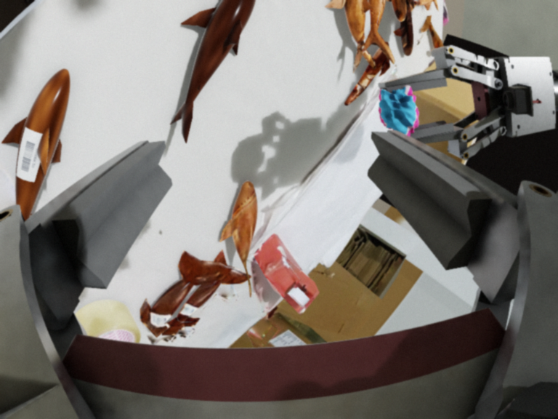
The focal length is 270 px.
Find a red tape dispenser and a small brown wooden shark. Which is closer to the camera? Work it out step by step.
Red tape dispenser: pixel (268, 256), depth ≈ 52.1 cm
Small brown wooden shark: pixel (248, 206), depth ≈ 39.5 cm
Depths: 39.5 < 52.1
Answer: small brown wooden shark
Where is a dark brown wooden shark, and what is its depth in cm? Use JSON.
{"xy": [230, 22], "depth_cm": 21.9}
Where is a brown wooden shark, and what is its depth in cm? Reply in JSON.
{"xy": [35, 140], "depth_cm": 15.1}
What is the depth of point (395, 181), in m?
0.09
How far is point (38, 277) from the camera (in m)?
0.04
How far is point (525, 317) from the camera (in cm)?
1.5
